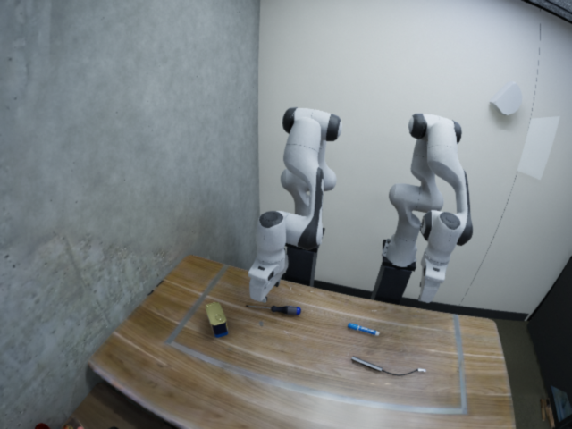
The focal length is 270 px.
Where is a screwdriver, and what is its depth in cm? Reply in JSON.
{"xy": [281, 309], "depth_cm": 97.3}
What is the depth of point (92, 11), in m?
0.488
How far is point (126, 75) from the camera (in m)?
0.709
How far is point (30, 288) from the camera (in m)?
0.501
